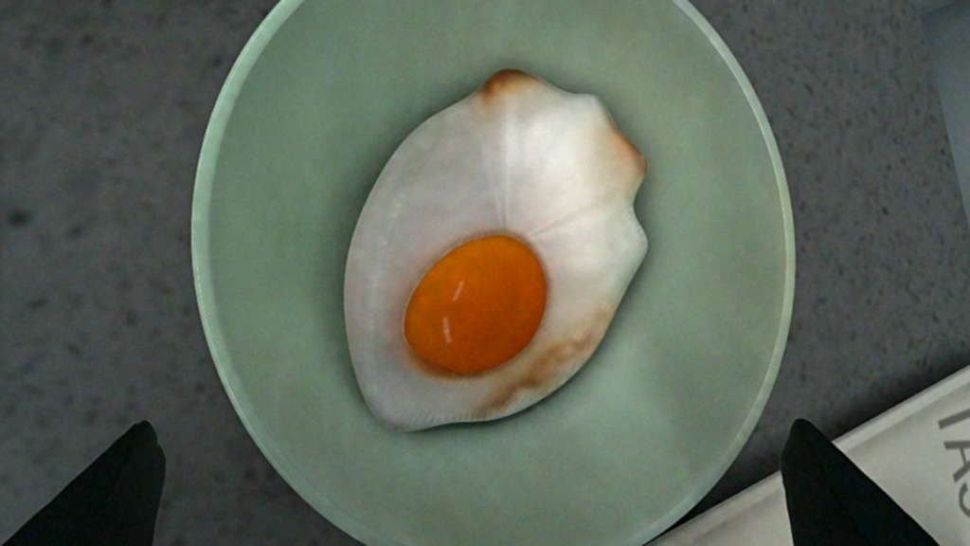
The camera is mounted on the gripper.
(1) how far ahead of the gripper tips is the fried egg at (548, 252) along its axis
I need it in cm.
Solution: Ignoring sideways offset, the fried egg at (548, 252) is ahead of the fingertips along the approach axis by 9.5 cm.
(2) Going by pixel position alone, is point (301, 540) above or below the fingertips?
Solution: Point (301, 540) appears below the fingertips in the camera image.
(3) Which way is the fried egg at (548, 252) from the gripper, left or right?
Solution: Relative to the gripper, the fried egg at (548, 252) is on the right.
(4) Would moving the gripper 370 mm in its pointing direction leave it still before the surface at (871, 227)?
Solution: no
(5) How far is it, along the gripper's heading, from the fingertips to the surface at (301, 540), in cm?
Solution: To be level with the surface at (301, 540), the gripper must still advance 4.7 cm.
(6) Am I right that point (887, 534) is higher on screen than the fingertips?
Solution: No.
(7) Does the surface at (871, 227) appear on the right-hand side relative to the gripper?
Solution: yes
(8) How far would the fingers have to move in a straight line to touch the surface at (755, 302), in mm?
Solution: Right now, the surface at (755, 302) is 107 mm from the gripper tips.
